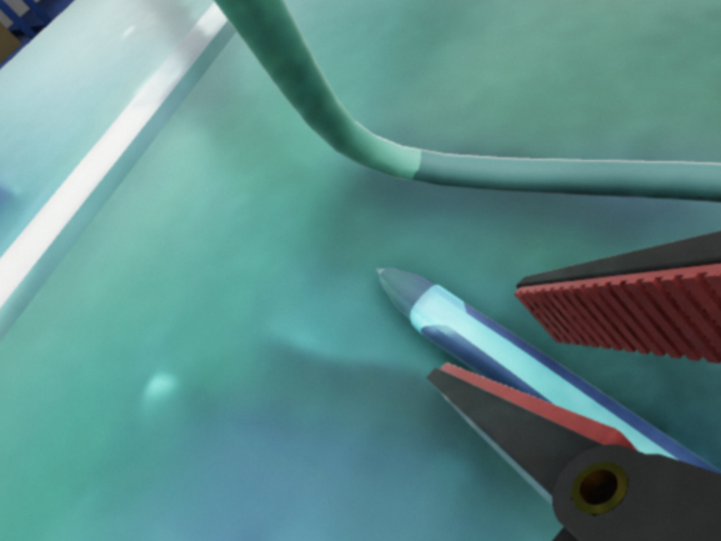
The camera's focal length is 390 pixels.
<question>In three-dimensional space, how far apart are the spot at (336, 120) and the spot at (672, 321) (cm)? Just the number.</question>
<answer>7.8</answer>
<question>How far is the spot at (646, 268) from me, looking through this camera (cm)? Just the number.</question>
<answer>7.2</answer>
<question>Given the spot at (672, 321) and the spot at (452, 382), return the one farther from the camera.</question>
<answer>spot at (452, 382)</answer>
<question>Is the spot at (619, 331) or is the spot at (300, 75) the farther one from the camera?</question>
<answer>spot at (619, 331)</answer>
